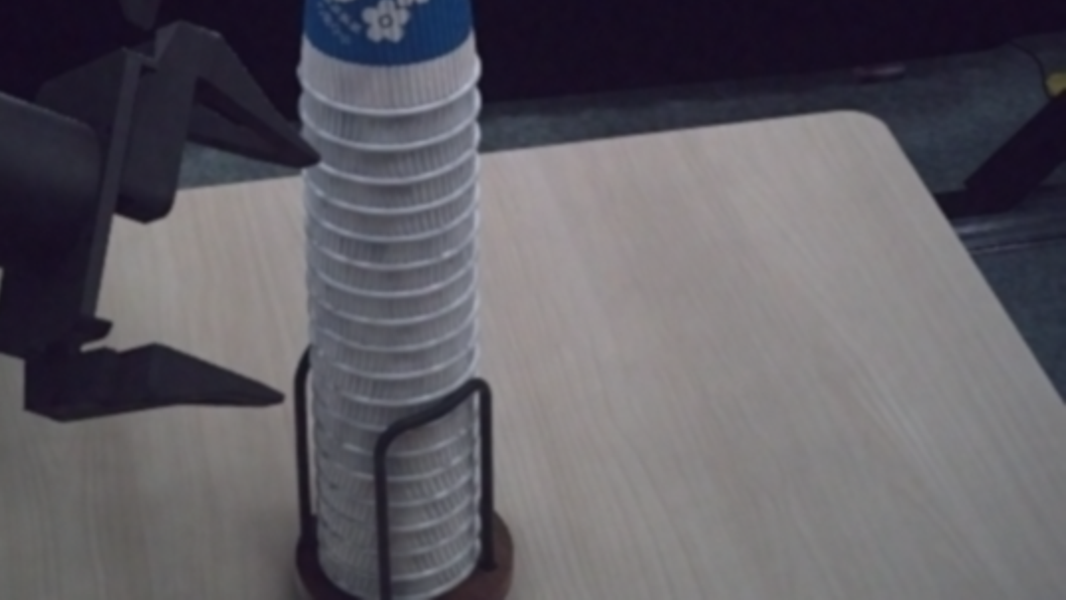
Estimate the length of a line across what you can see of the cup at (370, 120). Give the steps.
True size ≈ 7.4 cm
Opposite edges: (303, 122), (476, 118)
Size in pixels = sqrt((476 - 303)^2 + (122 - 118)^2) = 173 px
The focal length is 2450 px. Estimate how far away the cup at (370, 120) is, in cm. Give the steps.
Distance from the camera = focal length * true size / size in pixels = 2450 * 7.4 / 173 = 104.8 cm
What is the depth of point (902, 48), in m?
2.725
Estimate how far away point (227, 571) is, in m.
1.209
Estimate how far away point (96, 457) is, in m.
1.282
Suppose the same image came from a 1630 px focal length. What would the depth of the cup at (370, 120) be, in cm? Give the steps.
Distance from the camera = focal length * true size / size in pixels = 1630 * 7.4 / 173 = 69.7 cm
